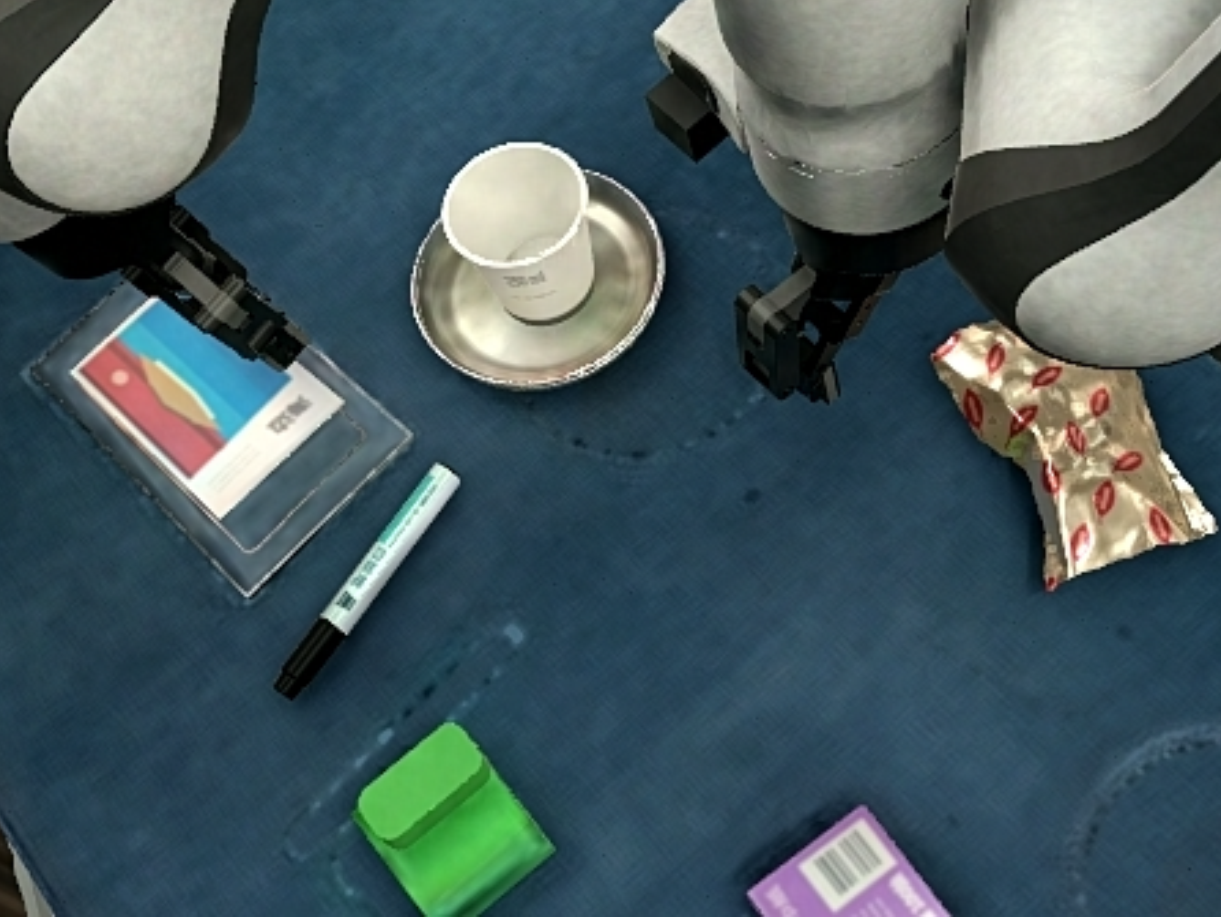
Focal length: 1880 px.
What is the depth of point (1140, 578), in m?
0.855
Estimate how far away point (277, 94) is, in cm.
113.8
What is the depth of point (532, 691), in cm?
91.1
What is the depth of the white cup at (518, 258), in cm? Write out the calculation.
Actual size ≈ 9.6 cm
Endpoints: (510, 142), (523, 322)
Size in pixels = √((523 - 510)² + (322 - 142)²) = 180 px
Distance from the camera = focal length × actual size / size in pixels = 1880 × 9.6 / 180 = 100.3 cm
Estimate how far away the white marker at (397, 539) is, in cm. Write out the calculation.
Actual size ≈ 9.8 cm
Endpoints: (335, 623), (451, 468)
Size in pixels = √((451 - 335)² + (623 - 468)²) = 194 px
Distance from the camera = focal length × actual size / size in pixels = 1880 × 9.8 / 194 = 95.0 cm
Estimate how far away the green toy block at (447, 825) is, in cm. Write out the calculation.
Actual size ≈ 7.9 cm
Endpoints: (398, 761), (500, 895)
Size in pixels = √((500 - 398)² + (895 - 761)²) = 168 px
Distance from the camera = focal length × actual size / size in pixels = 1880 × 7.9 / 168 = 88.4 cm
